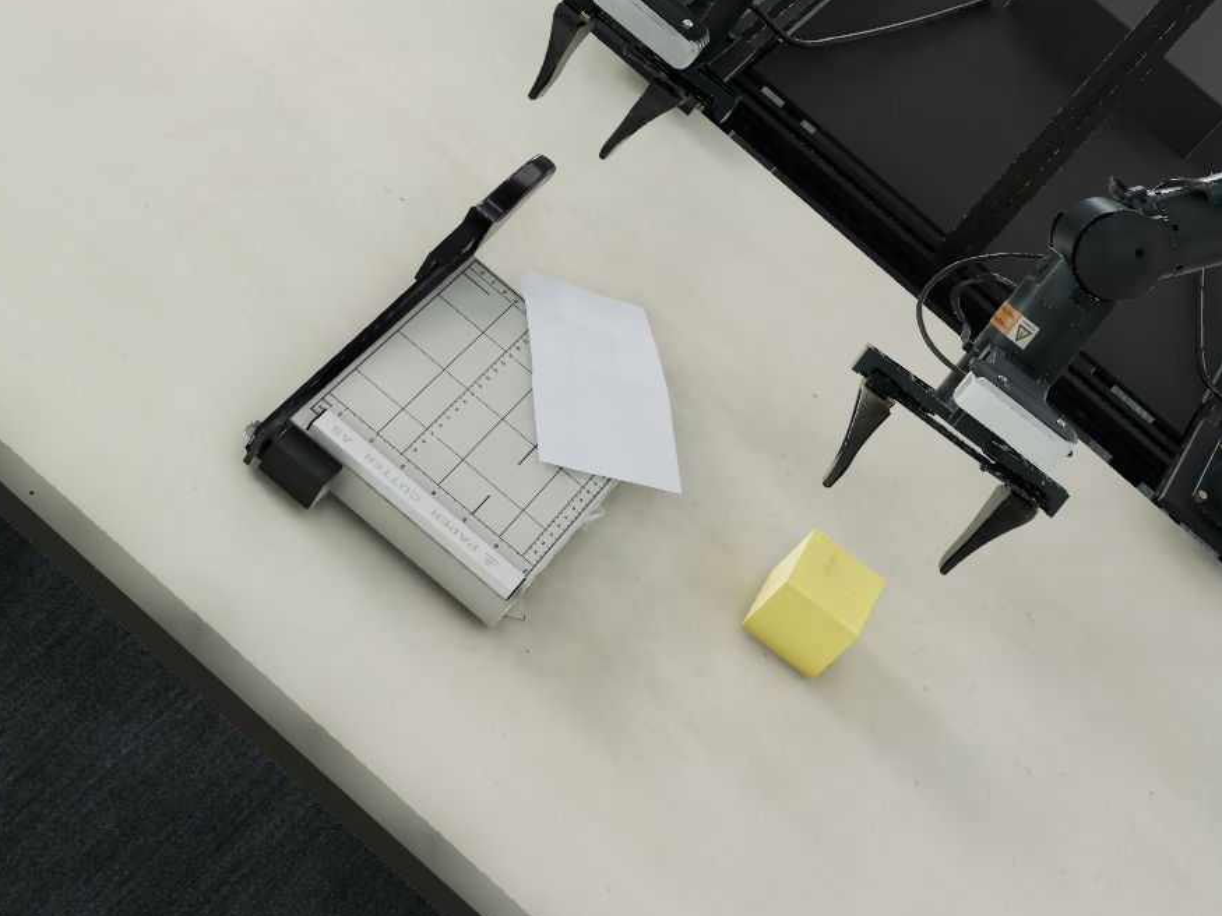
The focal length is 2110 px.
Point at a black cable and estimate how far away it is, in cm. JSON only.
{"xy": [806, 43], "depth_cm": 183.5}
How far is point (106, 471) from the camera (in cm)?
124.9
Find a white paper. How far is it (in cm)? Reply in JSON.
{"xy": [580, 373], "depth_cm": 142.4}
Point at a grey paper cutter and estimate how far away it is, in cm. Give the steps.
Location: (460, 387)
Endpoints: (351, 351), (568, 539)
Apparent size = √((568 - 351)² + (539 - 351)²) = 287 px
Actual size ≈ 18.3 cm
Distance = focal length · actual size / apparent size = 2110 · 18.3 / 287 = 134.5 cm
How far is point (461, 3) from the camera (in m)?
1.67
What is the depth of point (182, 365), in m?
1.32
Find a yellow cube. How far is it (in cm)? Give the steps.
Location: (823, 581)
Endpoints: (777, 653), (851, 555)
Apparent size = √((851 - 777)² + (653 - 555)²) = 123 px
Actual size ≈ 8.2 cm
Distance = focal length · actual size / apparent size = 2110 · 8.2 / 123 = 140.7 cm
